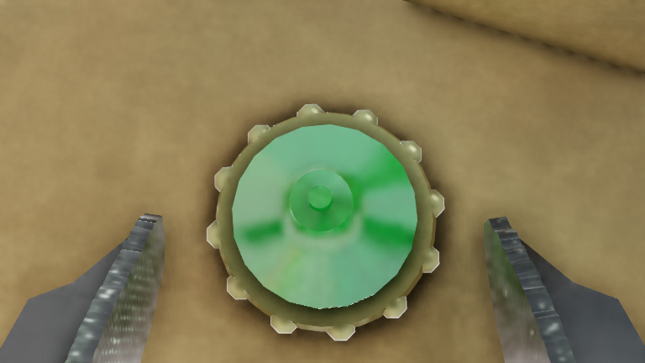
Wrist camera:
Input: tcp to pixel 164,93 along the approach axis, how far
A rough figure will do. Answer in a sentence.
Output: Along the gripper's pointing direction, pixel 164,93 lies ahead of the fingertips by 0.03 m.
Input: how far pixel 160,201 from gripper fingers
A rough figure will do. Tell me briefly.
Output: Distance from the fingertips to pixel 160,201: 0.04 m.
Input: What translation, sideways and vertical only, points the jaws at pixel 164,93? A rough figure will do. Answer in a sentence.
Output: You point straight at pixel 164,93 after moving 0.04 m left and 0.02 m up.
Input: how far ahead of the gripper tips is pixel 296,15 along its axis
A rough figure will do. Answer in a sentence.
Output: Along where the gripper points, the separation between its tips and pixel 296,15 is 0.04 m.
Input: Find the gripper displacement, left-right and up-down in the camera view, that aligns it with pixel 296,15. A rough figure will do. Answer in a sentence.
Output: The gripper is lined up with pixel 296,15 once it moves 0.01 m left and 0.03 m up.
